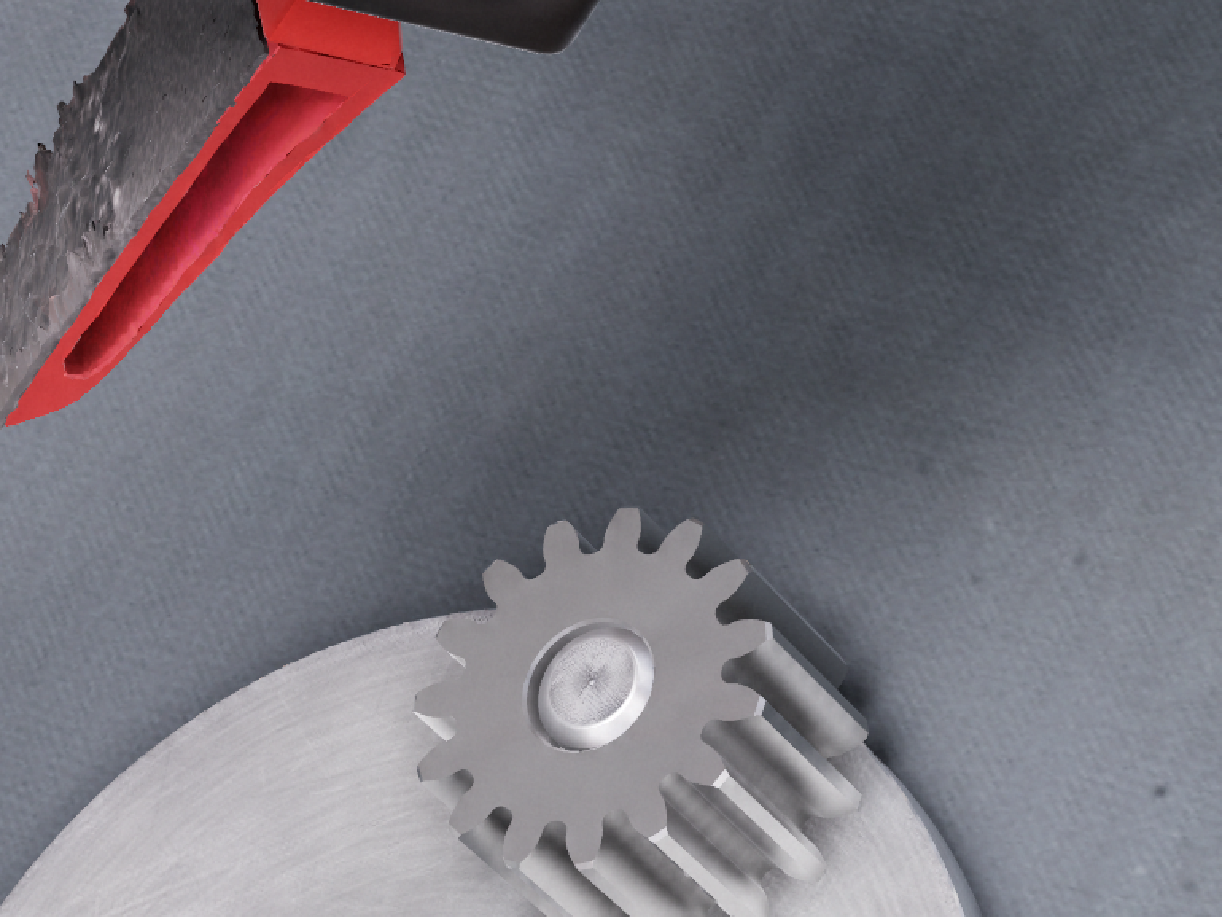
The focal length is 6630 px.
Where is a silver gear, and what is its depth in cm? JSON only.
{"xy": [743, 815], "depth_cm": 69.2}
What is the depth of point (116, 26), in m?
0.82
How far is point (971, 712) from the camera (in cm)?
71.5
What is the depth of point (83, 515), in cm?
78.7
